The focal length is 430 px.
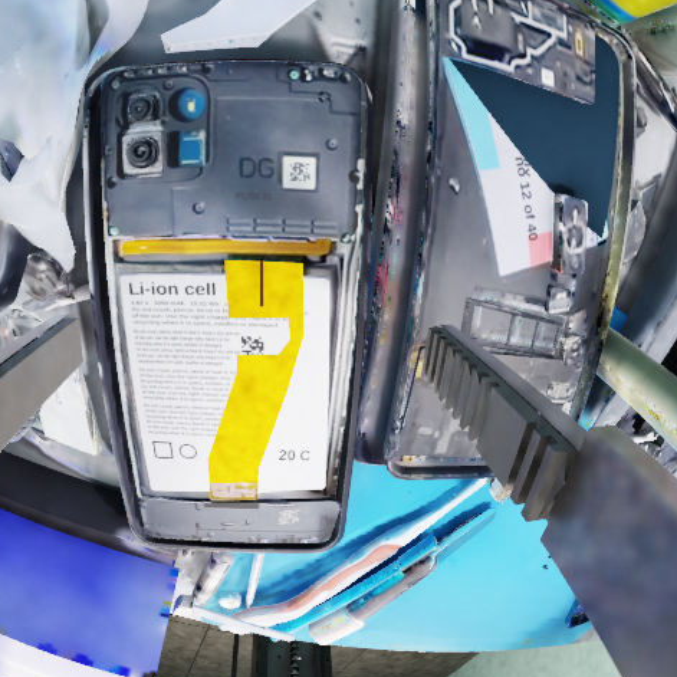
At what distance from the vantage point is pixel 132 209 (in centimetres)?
10.5

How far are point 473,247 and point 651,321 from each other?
0.090m

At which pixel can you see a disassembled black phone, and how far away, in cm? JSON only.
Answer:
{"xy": [490, 210], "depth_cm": 12.1}

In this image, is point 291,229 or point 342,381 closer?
point 291,229

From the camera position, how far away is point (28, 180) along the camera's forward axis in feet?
0.199

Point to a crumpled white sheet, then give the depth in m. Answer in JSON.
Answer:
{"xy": [13, 2], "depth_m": 0.055}

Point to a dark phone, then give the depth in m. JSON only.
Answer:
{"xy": [380, 370], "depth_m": 0.136}

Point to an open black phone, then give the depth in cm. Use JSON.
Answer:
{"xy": [247, 339], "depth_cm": 12.4}

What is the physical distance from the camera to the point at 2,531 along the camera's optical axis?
0.125m

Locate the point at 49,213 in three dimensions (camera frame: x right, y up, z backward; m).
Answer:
(-0.063, 0.029, -0.078)

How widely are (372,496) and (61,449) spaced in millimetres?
142

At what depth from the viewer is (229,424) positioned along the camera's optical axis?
5.21 inches

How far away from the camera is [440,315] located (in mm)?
130

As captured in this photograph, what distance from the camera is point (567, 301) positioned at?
0.133 meters

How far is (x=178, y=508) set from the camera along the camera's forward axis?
14.1 centimetres

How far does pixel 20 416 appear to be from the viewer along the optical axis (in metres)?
0.060

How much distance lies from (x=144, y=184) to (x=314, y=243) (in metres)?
0.050

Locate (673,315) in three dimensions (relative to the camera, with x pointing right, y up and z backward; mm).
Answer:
(134, 11, -137)

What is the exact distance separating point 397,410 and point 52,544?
0.147 m

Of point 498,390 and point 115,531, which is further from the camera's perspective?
point 115,531

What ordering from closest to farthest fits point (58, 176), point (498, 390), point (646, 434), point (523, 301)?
point (498, 390), point (58, 176), point (523, 301), point (646, 434)

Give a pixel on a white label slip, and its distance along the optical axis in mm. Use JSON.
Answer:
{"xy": [242, 16], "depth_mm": 95}
